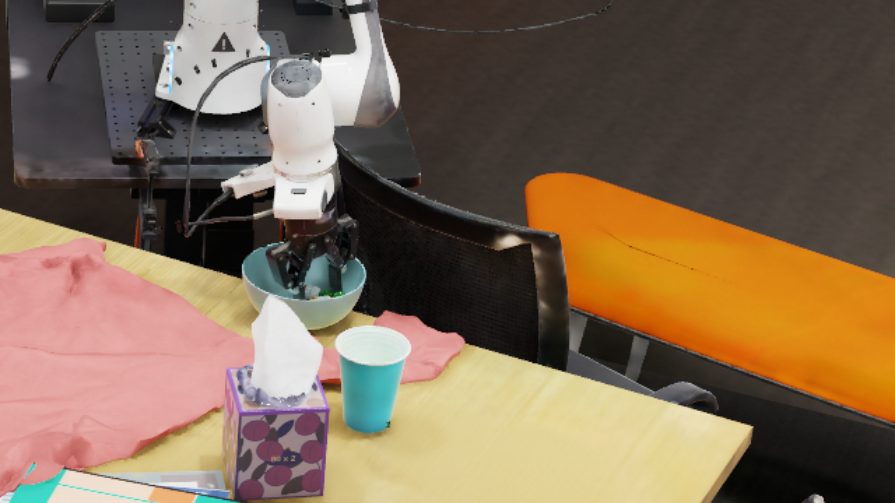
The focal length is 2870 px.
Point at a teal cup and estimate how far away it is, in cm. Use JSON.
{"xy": [385, 354], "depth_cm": 372.5}
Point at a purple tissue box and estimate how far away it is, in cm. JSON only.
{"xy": [284, 442], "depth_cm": 351.5}
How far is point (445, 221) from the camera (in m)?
3.931
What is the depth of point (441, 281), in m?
4.056
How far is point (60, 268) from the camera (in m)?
3.961
